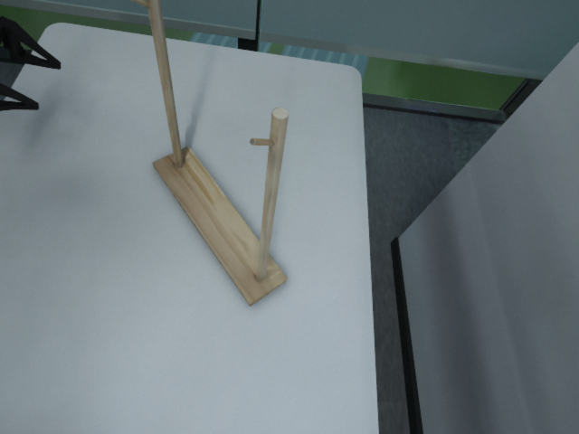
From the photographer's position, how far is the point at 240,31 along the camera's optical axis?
144.7 centimetres

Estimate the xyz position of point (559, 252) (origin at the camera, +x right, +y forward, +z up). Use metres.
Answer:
(0.523, 0.723, -0.069)

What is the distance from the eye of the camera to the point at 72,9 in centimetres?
139.2

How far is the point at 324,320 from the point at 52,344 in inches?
16.77

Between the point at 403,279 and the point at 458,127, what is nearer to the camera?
the point at 403,279

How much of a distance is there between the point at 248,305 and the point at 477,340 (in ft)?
2.15

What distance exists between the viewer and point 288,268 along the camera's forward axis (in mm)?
673

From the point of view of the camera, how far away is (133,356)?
573 mm

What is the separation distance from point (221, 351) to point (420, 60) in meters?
1.43

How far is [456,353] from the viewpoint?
1039 millimetres

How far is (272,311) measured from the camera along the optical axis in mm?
633

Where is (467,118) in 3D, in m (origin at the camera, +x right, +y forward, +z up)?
(0.933, 1.960, 0.515)

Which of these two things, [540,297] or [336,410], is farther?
[540,297]

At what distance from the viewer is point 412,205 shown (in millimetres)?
1666

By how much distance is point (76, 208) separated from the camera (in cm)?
67.4

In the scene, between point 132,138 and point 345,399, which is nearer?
point 345,399

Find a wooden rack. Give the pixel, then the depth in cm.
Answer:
[243,252], 65.7 cm

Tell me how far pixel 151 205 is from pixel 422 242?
0.94 metres
